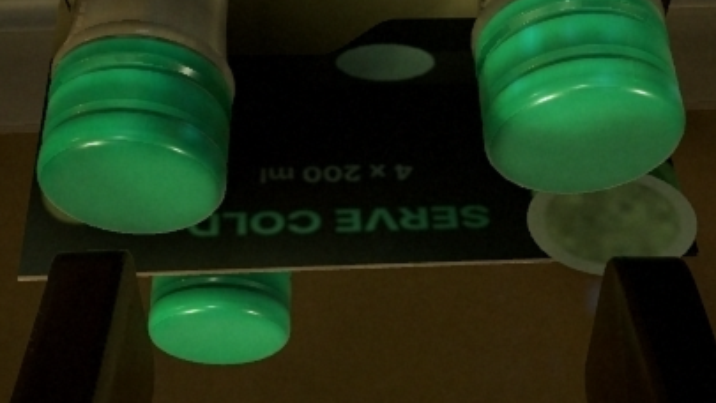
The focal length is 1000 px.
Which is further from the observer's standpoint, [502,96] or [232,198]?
[232,198]

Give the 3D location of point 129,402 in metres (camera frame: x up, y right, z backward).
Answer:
(-0.020, -0.023, -0.099)

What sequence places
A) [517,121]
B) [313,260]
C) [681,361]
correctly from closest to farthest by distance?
[681,361]
[517,121]
[313,260]

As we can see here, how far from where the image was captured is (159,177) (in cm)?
13.1

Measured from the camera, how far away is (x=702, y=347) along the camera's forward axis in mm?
89

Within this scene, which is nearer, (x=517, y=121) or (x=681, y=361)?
(x=681, y=361)

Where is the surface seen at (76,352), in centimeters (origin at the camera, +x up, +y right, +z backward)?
(-1.3, -2.5, -8.8)

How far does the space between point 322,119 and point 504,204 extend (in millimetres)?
34

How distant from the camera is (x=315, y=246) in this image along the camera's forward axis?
159mm

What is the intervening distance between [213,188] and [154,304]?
0.156ft

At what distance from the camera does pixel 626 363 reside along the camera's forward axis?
0.306 feet

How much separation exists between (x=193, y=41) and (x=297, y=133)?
0.125 feet

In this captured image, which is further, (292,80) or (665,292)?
(292,80)

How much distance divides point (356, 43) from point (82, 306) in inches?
3.93

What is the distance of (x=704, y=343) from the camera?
8.9 cm

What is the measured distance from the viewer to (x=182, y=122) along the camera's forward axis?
0.423 ft

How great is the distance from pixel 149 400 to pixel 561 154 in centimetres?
5.9

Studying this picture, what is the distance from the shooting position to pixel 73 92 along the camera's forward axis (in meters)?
0.130

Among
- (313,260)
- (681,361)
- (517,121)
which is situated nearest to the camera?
(681,361)

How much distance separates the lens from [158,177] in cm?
13.1

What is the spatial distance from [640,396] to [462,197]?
0.077m

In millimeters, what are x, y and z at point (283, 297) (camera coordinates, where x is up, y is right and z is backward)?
(-17, -13, -178)

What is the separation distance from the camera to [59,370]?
8.7 cm
